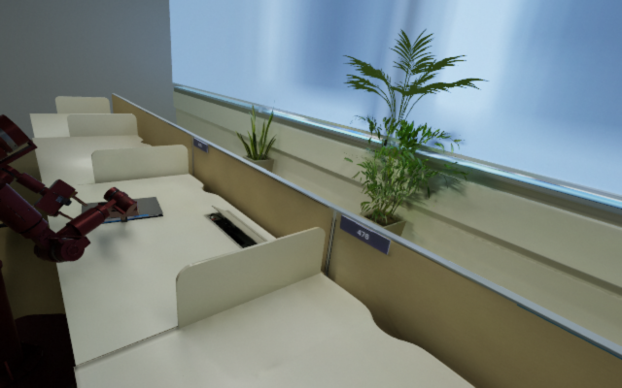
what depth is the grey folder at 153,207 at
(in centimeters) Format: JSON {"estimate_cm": 165.2}
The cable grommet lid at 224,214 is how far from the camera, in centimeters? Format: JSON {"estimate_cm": 158.8}
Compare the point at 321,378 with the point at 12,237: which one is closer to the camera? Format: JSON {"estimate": "point at 321,378"}
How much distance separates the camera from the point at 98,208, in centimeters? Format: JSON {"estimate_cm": 114.1}
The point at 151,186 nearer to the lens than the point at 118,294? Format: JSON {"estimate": false}
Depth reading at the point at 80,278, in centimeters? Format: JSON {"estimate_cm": 109.9}
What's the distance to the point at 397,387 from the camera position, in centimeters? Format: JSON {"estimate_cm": 82.8}
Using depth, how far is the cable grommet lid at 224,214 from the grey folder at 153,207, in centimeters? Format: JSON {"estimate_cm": 39.0}
